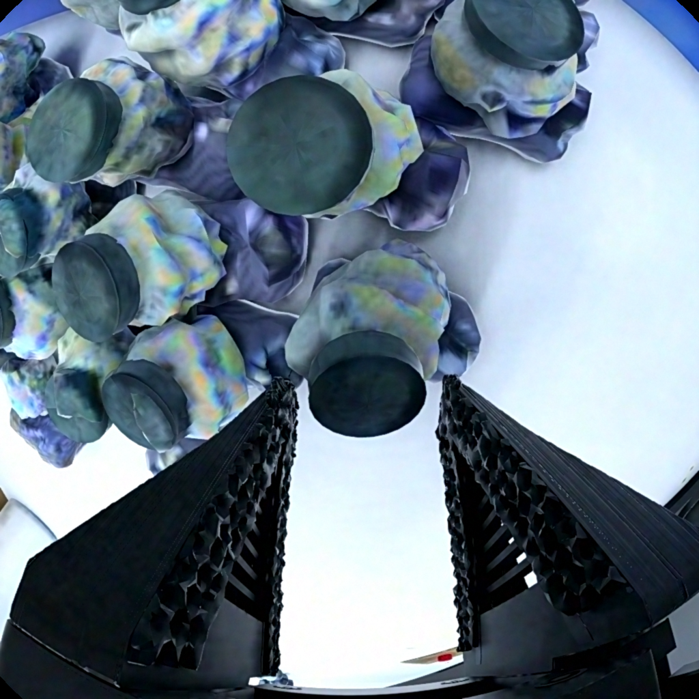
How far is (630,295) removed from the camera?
0.128m

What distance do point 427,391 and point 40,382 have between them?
8.37 inches

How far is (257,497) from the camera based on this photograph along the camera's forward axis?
0.055 metres

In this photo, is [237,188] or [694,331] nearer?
[237,188]

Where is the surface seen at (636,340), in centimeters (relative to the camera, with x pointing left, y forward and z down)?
(-16.5, 13.9, -0.5)

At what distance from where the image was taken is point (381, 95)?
66 millimetres

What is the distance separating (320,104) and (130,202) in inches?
2.33

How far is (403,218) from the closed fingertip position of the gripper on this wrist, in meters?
0.057

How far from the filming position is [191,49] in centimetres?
5.3

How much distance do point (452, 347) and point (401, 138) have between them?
0.072 metres

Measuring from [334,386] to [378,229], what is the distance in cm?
7.4

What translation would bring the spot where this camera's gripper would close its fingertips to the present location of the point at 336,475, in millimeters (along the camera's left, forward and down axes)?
(13, 84, 58)

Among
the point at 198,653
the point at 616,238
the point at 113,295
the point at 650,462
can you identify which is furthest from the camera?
the point at 650,462

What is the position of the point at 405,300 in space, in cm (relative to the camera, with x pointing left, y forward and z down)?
(-1.5, 8.5, -1.3)

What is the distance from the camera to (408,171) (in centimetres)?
9.4

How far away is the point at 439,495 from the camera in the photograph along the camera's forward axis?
185 millimetres

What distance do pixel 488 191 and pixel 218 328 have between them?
112 millimetres

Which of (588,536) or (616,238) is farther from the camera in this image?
(616,238)

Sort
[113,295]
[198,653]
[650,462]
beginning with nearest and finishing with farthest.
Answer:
1. [198,653]
2. [113,295]
3. [650,462]

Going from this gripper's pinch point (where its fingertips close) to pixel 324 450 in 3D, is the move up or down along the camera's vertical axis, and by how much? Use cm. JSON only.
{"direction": "down", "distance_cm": 4.0}

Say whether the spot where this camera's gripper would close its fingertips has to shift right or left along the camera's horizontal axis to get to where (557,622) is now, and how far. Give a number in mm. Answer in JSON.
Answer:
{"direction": "right", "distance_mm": 25}

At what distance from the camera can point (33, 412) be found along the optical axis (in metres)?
0.124

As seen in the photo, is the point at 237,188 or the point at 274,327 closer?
the point at 237,188

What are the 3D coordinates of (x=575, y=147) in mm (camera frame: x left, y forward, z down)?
(-98, 100, -88)

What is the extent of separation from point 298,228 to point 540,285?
106 mm

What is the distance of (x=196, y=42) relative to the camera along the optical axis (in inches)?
2.04

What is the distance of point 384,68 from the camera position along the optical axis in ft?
0.302
